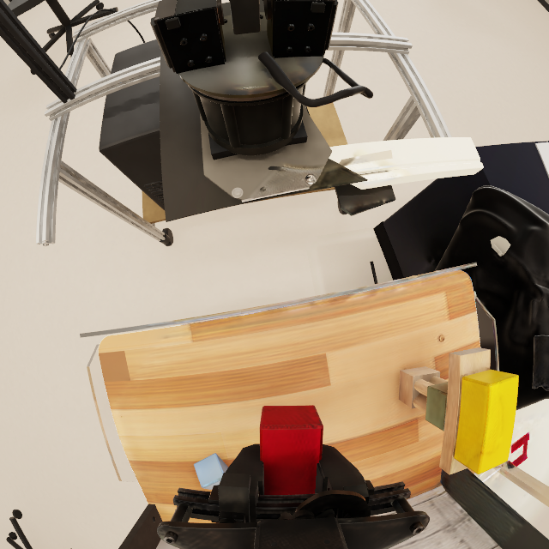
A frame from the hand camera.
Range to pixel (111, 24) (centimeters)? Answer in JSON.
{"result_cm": 30.4}

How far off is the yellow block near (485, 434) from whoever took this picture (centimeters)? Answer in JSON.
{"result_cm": 11.3}

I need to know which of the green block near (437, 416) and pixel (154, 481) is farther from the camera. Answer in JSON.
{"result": "pixel (154, 481)"}

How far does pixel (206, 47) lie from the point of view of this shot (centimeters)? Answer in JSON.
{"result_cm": 13.1}

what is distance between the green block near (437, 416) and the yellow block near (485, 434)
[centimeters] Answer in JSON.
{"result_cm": 5.4}

